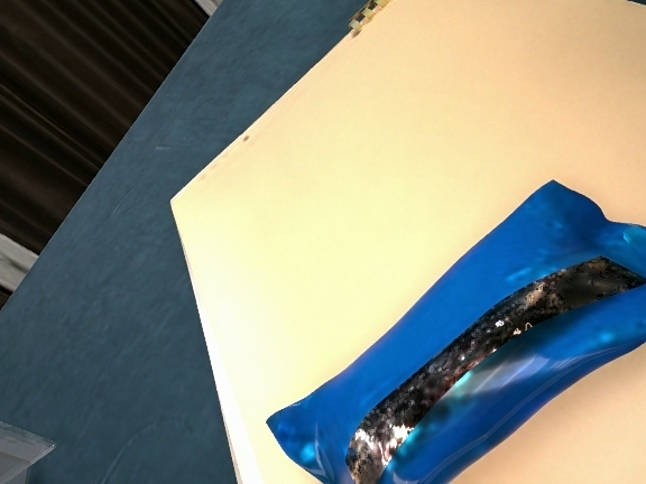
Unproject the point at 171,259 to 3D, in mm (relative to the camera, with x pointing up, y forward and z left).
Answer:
(-10, 327, 87)

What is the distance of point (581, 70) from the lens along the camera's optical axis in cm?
21.6

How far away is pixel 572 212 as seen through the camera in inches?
7.12

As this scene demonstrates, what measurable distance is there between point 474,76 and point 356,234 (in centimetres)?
8.4

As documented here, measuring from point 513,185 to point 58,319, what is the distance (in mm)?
298

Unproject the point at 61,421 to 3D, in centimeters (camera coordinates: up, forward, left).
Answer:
(-9.7, 30.6, 14.1)

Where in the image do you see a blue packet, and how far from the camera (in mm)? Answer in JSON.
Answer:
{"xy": [464, 336], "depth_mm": 156}

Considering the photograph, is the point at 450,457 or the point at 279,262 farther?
the point at 279,262

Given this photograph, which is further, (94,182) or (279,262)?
(94,182)

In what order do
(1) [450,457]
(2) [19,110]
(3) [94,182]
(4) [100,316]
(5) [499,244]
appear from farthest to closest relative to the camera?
(2) [19,110], (3) [94,182], (4) [100,316], (5) [499,244], (1) [450,457]

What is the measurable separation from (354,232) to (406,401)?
0.323 ft

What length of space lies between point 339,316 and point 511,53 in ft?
0.42

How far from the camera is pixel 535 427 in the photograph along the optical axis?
0.16 metres

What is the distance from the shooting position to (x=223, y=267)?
0.926 ft

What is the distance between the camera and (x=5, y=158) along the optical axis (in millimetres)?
661

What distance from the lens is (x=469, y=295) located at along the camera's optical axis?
0.17 meters

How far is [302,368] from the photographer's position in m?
0.22

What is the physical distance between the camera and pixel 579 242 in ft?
0.56
